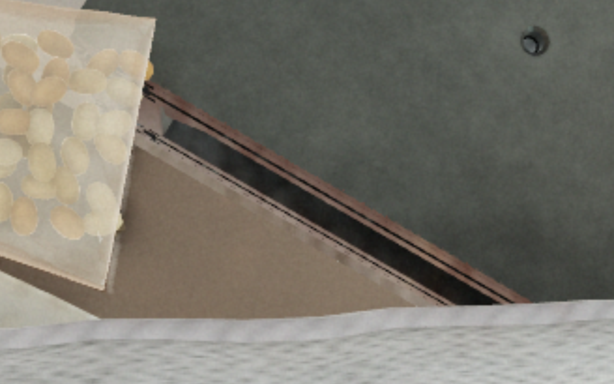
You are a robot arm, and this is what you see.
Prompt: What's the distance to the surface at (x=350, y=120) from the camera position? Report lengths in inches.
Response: about 20.5 inches

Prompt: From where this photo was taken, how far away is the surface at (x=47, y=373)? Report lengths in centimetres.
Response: about 21.5 centimetres

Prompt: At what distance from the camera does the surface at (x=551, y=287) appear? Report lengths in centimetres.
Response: about 52.1 centimetres

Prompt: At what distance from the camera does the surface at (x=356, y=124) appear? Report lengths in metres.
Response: about 0.521 metres

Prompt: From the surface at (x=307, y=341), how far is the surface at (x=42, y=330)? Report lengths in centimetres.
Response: about 4.5 centimetres

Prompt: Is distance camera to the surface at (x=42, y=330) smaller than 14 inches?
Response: yes

